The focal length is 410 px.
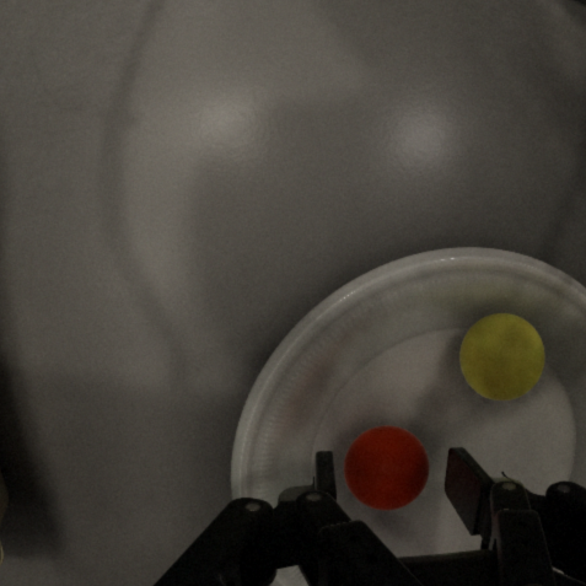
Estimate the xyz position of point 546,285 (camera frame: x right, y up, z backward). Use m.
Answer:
(0.113, 0.007, -0.160)

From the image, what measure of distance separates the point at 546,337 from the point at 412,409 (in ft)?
0.26

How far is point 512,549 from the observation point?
2.74 inches

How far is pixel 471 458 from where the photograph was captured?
0.14 m

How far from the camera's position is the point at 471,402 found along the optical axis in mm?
187

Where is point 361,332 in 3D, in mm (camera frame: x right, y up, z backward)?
(30, -17, -174)

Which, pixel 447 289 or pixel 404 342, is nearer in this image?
pixel 447 289

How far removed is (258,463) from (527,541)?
0.12 meters

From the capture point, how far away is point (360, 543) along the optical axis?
7.9cm

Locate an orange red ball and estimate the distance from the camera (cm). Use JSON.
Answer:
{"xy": [382, 471], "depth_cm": 15.2}

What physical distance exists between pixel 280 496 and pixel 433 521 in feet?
0.39

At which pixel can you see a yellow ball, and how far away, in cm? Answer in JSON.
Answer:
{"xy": [503, 348], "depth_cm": 14.9}

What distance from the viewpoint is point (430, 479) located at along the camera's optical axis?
7.41 inches

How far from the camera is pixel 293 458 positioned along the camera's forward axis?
7.22 inches

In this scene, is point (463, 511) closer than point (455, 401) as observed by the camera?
Yes

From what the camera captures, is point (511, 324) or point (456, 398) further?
point (456, 398)

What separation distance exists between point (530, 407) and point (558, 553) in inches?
3.96

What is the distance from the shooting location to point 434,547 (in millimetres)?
188

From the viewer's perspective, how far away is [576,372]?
173mm
